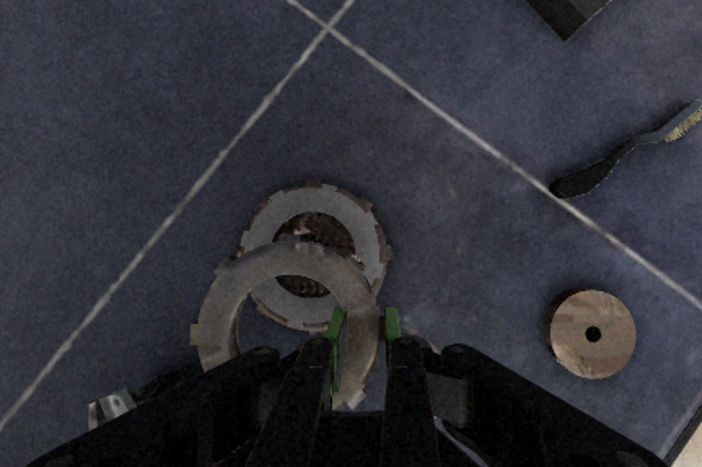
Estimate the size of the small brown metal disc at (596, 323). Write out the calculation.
Real span ≈ 6.5 cm
Opposite edges: (558, 362), (620, 301)
Span in pixels = √((620 − 558)² + (362 − 301)²) = 87 px
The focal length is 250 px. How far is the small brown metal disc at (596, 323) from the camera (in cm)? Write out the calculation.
Distance from the camera = focal length × real span ÷ span in pixels = 250 × 6.5 ÷ 87 = 18.7 cm
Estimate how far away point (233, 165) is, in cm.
19.7
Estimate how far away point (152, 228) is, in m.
0.19
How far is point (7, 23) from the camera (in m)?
0.20
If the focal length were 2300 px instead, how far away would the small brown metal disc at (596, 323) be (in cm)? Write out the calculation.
Distance from the camera = focal length × real span ÷ span in pixels = 2300 × 6.5 ÷ 87 = 171.8 cm
